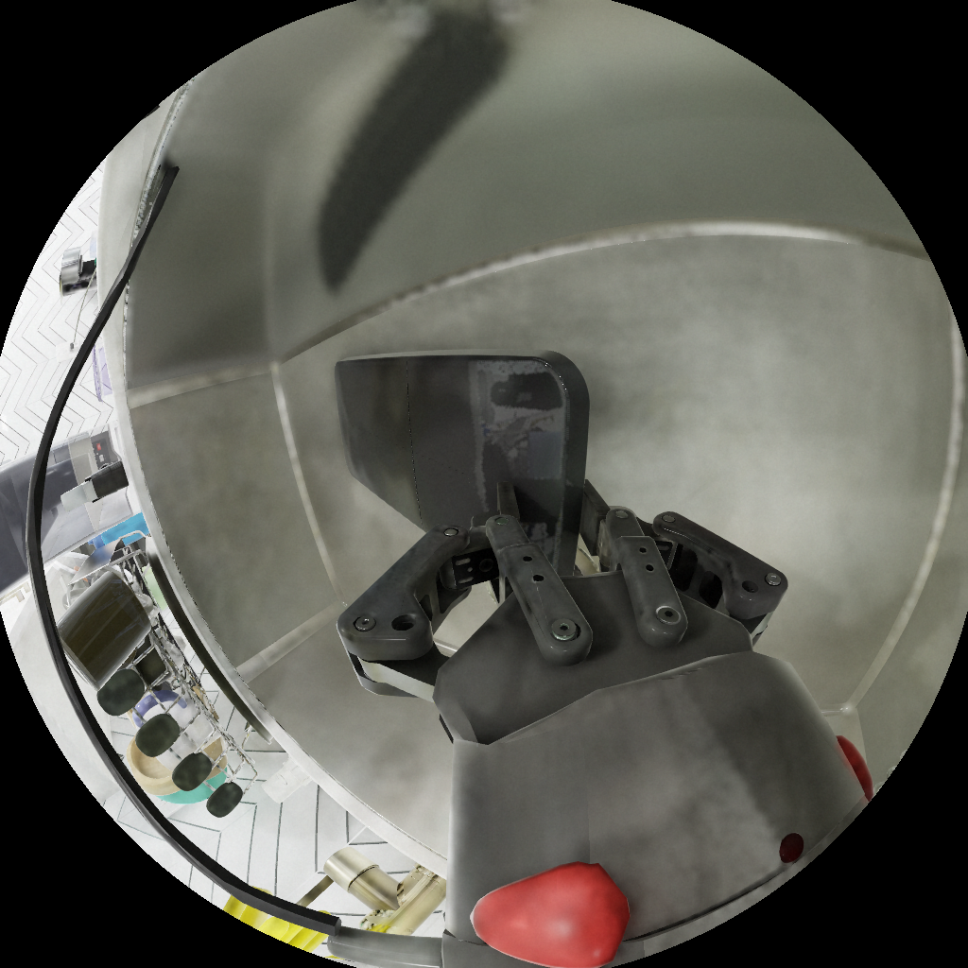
The lateral correction needed for the black dish rack near x=189, y=631 is to the left.
Along the gripper's pointing direction, the black dish rack near x=189, y=631 lies ahead of the fingertips by 1.0 cm.
To face the black dish rack near x=189, y=631 head-on, the arm should shift in its camera frame down.
